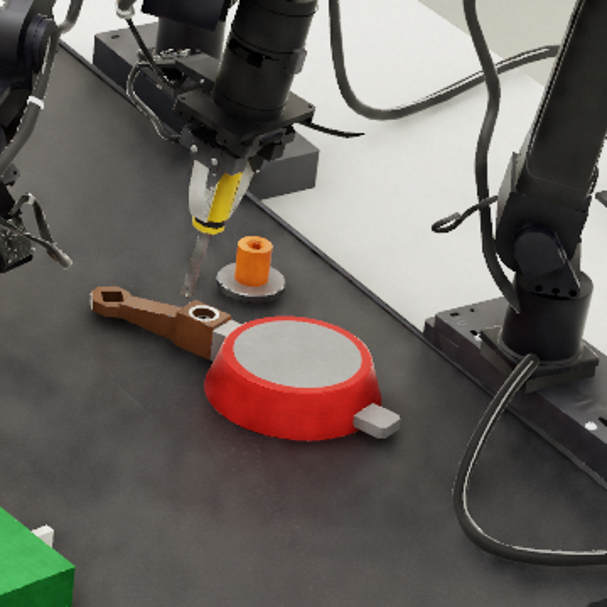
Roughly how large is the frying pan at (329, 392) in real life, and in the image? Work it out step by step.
Real size ≈ 13.3 cm
Edges: (205, 378), (377, 378)
Size in the image = 377 - 205 = 172 px
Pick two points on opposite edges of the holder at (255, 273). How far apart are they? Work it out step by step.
Real size ≈ 4.8 cm
Edges: (237, 247), (258, 303)
Size in the image = √((258 - 237)² + (303 - 247)²) = 60 px
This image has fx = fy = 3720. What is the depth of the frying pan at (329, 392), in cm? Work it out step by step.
Distance = focal length · real size / size in the image = 3720 · 13.3 / 172 = 287.7 cm
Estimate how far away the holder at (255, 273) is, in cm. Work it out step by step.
Distance = focal length · real size / size in the image = 3720 · 4.8 / 60 = 297.6 cm
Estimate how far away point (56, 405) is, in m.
2.868
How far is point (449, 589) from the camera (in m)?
2.690
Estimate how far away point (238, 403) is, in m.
2.859
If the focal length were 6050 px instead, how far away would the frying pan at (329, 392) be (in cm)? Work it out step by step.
Distance = focal length · real size / size in the image = 6050 · 13.3 / 172 = 467.8 cm
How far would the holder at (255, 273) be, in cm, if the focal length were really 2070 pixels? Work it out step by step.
Distance = focal length · real size / size in the image = 2070 · 4.8 / 60 = 165.6 cm
